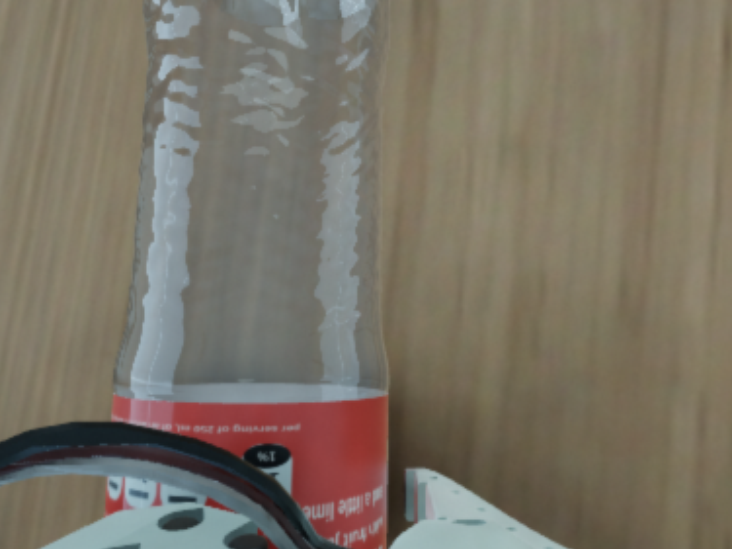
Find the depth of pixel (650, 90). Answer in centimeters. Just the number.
15.6
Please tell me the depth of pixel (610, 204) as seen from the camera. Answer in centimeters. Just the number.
15.5
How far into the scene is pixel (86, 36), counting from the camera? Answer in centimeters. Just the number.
21.3
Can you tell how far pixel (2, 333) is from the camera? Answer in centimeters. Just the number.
20.6
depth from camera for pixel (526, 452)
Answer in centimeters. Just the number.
15.3
